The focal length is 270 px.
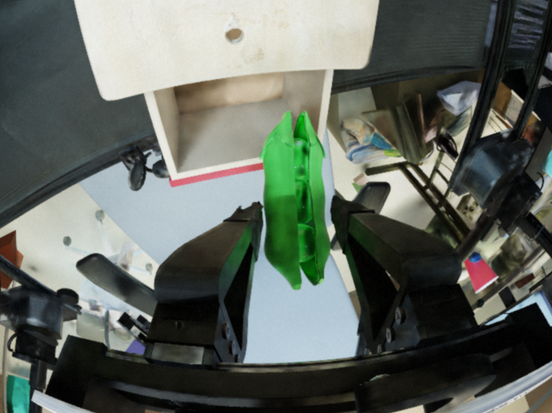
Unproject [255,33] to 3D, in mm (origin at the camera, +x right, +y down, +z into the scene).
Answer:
(-10, -83, 113)

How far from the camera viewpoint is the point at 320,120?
177 mm

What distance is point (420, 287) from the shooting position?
69mm

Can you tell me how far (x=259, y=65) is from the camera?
12.7cm

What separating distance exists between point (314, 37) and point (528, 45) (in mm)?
456

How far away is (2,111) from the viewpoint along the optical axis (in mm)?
166

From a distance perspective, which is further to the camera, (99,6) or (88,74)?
(88,74)

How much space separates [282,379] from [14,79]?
309mm

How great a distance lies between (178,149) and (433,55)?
30.4 cm

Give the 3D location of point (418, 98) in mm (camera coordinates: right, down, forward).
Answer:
(311, -234, 508)

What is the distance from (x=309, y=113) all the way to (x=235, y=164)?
0.213 feet

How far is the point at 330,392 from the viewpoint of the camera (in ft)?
0.165

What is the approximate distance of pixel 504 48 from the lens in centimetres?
24.1

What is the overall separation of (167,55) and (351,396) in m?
0.148

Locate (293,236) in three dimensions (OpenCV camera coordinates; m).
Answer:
(0.008, 0.014, 0.126)

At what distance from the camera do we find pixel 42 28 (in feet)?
0.442

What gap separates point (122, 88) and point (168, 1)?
4.9 centimetres

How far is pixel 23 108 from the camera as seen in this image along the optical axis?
0.579 ft

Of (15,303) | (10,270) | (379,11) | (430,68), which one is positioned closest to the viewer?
(379,11)

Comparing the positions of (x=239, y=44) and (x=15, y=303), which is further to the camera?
(x=15, y=303)

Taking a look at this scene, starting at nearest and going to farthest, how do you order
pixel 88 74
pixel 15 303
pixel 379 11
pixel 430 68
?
1. pixel 88 74
2. pixel 379 11
3. pixel 430 68
4. pixel 15 303

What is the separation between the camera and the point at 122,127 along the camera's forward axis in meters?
0.236
